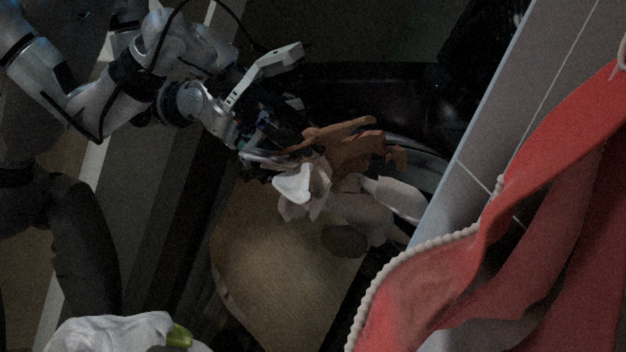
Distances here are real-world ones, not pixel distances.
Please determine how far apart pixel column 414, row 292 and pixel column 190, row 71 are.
about 43 cm
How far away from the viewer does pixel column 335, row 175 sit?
about 120 cm
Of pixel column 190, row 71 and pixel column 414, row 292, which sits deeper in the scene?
pixel column 190, row 71
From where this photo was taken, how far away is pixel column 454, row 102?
about 184 cm
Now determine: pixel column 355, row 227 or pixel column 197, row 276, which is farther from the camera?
pixel column 197, row 276
